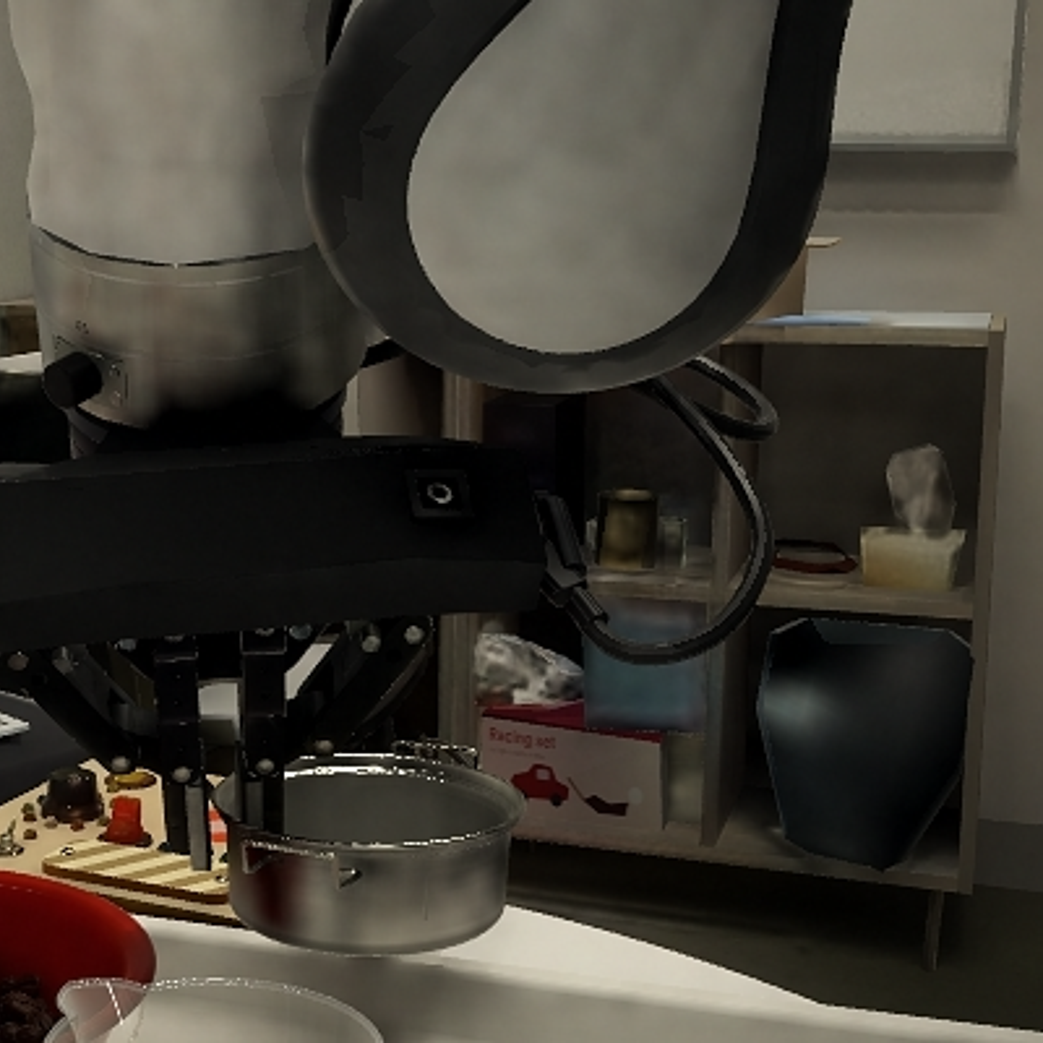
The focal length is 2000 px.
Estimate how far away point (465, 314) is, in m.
0.386
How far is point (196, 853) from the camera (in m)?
0.623
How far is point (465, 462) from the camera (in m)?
0.479
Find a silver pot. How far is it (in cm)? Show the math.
Pixel: (408, 835)
Edge pixels: (227, 877), (510, 830)
Span in pixels = sqrt((510 - 227)**2 + (877 - 830)**2) = 287 px
Real span ~ 8.9 cm
Distance = focal length * real span / span in pixels = 2000 * 8.9 / 287 = 62.0 cm
